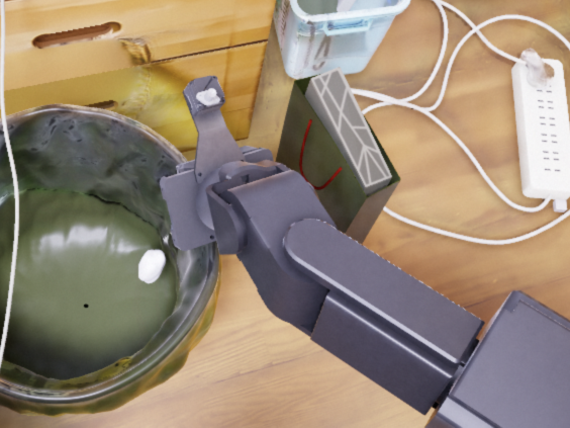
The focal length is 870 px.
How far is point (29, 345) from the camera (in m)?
0.928
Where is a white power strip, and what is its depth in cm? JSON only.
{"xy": [544, 102], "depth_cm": 122.3}
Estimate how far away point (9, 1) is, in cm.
78.5
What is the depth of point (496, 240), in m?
1.163
